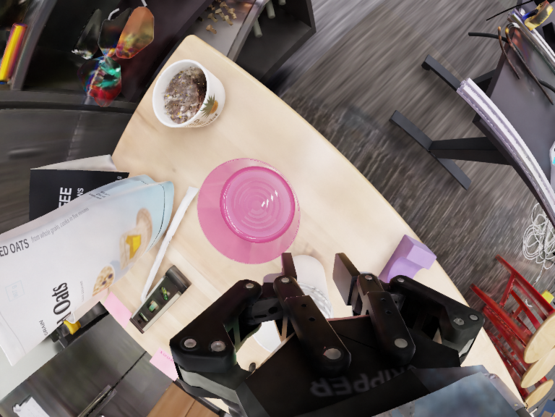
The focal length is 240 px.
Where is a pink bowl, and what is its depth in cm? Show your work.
Pixel: (244, 205)
Opposite edges: (210, 173), (286, 249)
Size in the image = √((286 - 210)² + (249 - 173)²) = 107 px
Physical size ≈ 12.3 cm
Depth = focal length × physical size / size in the image = 240 × 12.3 / 107 = 27.6 cm
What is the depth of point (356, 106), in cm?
114.8
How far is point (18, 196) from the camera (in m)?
0.36
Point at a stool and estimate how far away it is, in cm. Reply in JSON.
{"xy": [525, 288], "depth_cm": 75.5}
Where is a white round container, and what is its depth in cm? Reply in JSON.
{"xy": [208, 105], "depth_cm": 23.8}
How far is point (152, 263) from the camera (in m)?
0.36
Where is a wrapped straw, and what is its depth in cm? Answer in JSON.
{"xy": [170, 232], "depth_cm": 32.6}
